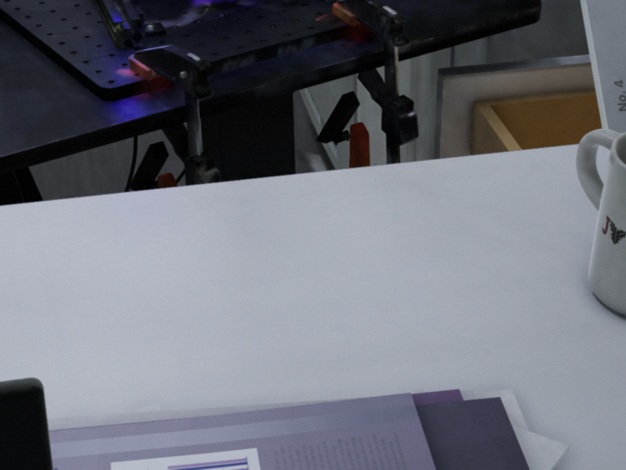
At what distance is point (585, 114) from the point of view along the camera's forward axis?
149.1cm

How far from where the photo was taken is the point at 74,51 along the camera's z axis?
1349 millimetres

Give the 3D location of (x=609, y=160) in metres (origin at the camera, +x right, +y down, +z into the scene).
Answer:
(0.197, -0.049, 0.996)

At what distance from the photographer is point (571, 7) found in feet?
6.829

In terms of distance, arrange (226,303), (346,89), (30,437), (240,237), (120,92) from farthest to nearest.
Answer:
(346,89) > (120,92) > (240,237) > (226,303) > (30,437)

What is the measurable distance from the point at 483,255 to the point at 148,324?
0.249 m

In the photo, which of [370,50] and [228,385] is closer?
[228,385]

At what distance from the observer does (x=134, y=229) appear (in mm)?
1111

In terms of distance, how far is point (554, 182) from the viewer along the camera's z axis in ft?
3.845

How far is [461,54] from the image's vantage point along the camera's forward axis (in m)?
2.037

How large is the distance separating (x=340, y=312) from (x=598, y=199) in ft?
0.674

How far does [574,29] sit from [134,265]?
118.7 cm

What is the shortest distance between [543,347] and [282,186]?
279 mm

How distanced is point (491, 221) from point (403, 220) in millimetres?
65

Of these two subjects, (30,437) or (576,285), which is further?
(576,285)

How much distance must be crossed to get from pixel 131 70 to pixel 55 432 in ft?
1.712

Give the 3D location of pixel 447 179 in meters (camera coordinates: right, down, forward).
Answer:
(0.106, -0.044, 1.177)

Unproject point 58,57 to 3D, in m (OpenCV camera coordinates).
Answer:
(-0.229, -0.160, 1.347)

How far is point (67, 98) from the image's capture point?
129.2cm

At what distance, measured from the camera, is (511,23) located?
1.441 metres

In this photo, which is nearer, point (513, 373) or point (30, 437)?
point (30, 437)

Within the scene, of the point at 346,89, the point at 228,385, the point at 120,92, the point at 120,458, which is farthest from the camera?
the point at 346,89

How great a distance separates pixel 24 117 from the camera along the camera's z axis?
1261 millimetres
